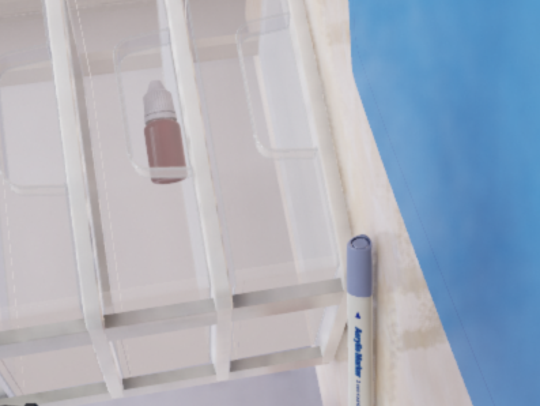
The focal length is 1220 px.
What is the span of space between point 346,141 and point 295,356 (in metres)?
0.194

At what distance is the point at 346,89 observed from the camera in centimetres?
58.5

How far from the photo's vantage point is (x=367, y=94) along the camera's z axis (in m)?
0.496

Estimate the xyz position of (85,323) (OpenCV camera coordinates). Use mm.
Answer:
(-93, 60, 617)

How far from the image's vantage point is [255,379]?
2.990 feet

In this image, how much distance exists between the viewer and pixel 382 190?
532mm

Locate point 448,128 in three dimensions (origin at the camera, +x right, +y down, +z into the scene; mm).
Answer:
(54, -22, 365)

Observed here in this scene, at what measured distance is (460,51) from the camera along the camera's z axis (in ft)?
1.089

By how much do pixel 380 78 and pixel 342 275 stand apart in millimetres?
186

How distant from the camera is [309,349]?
0.755m

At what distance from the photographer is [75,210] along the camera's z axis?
2.045ft

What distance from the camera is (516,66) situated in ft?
0.928

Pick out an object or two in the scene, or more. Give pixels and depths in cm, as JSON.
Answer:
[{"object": "white plastic bin", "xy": [101, 70], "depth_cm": 65.3}, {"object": "white marker", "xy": [357, 322], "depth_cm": 59.5}]
